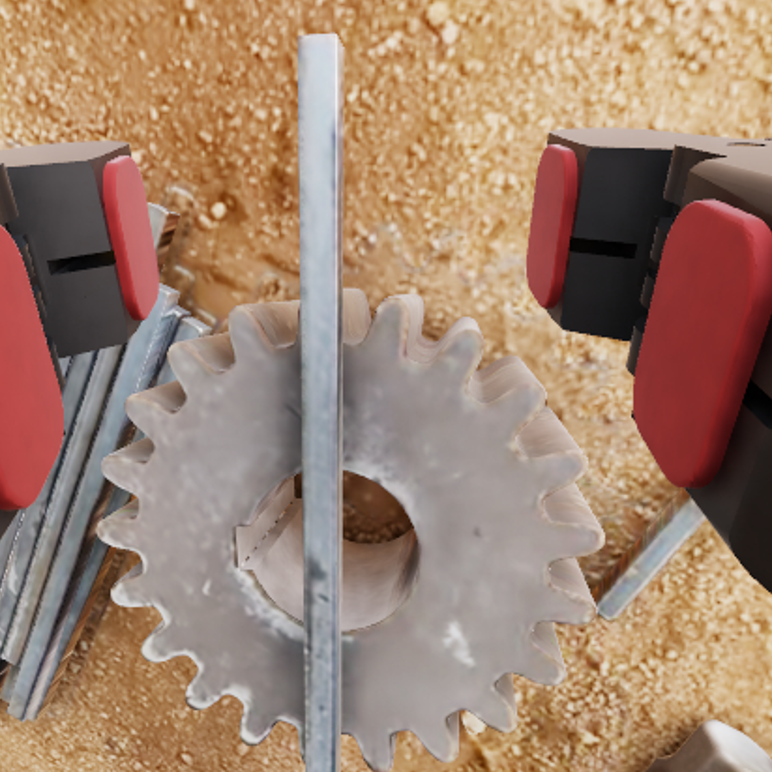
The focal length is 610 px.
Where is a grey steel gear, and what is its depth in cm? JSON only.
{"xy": [461, 602], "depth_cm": 20.8}
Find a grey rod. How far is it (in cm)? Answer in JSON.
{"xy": [323, 756], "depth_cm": 21.9}
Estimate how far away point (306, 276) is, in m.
0.18
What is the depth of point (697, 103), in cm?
23.1
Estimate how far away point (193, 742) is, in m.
0.34
